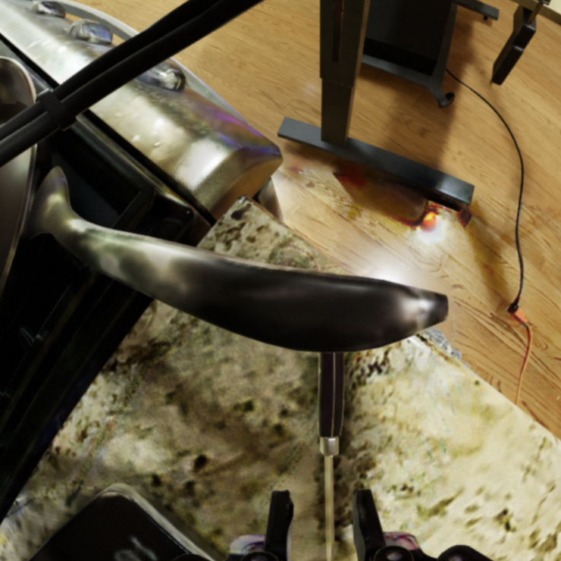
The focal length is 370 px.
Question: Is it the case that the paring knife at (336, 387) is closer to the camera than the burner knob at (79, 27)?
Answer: yes

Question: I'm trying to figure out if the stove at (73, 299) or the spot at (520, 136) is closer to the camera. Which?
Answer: the stove at (73, 299)

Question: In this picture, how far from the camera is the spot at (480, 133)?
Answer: 117 cm

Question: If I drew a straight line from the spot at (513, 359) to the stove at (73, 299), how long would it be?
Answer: 128 cm

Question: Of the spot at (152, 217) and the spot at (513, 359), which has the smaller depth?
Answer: the spot at (152, 217)

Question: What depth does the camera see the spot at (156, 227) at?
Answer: 23 cm

